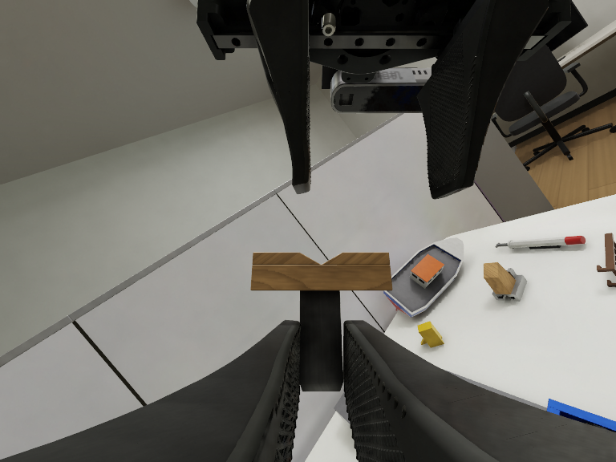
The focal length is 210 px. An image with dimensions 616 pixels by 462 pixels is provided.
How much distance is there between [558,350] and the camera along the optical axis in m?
0.266

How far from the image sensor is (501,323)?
340 millimetres

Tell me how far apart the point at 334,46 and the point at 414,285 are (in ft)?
1.669

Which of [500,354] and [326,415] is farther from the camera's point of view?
[326,415]

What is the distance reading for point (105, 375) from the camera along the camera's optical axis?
0.307 meters

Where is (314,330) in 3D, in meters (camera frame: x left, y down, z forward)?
(-0.002, 0.033, 0.070)

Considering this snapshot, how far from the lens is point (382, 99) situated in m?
0.174

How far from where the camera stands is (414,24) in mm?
104

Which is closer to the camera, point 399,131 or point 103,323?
point 103,323

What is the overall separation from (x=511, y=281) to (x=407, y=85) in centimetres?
39.4

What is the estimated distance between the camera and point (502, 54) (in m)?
0.080

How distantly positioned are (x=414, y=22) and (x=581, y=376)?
0.389 m

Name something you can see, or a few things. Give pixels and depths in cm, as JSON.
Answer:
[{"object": "yellow block", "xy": [431, 334], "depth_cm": 37.8}, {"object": "boat", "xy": [440, 268], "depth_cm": 46.9}]

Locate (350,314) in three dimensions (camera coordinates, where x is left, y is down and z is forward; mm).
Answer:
(-101, 199, 504)

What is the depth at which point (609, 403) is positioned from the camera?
0.208 metres

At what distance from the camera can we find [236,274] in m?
0.421

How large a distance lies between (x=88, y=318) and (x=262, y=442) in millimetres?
453

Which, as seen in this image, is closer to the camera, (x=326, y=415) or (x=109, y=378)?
(x=109, y=378)
